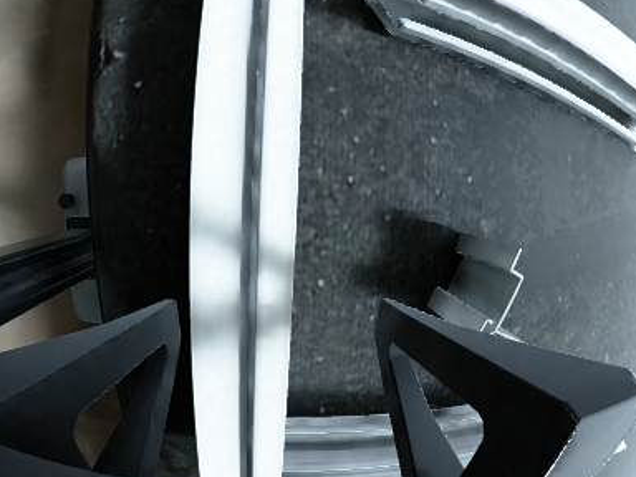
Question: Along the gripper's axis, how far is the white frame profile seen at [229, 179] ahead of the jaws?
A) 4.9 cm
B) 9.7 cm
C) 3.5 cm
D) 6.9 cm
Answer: C

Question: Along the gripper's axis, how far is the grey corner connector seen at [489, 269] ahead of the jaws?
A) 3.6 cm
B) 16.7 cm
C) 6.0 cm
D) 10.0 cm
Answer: C

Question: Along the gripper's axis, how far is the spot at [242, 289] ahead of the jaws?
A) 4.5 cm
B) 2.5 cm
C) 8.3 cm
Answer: B

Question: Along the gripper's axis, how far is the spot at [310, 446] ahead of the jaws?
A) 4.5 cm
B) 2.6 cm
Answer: A

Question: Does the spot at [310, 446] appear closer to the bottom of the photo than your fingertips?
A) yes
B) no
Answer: A

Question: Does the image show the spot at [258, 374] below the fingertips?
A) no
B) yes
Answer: B

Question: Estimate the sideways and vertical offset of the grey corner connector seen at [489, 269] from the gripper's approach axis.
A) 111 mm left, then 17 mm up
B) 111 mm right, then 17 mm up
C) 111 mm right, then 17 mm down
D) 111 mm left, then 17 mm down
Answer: C

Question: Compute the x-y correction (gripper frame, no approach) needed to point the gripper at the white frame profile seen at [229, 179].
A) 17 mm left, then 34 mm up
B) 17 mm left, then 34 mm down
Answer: A

